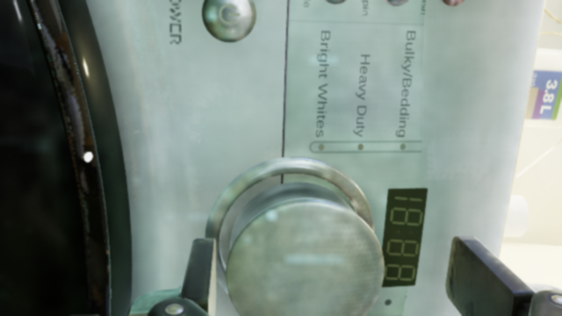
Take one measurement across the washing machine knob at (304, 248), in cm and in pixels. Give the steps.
True size: about 4.7 cm
Opposite edges: (229, 248), (380, 248)
Size in the image = 380 - 229 = 151 px
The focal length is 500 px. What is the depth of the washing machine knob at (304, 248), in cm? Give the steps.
Depth = focal length * true size / size in the image = 500 * 4.7 / 151 = 15.6 cm
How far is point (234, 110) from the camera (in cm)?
16.4
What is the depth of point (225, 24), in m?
0.156
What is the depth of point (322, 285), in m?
0.156
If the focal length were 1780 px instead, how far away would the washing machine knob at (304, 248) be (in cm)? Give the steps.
Depth = focal length * true size / size in the image = 1780 * 4.7 / 151 = 55.4 cm
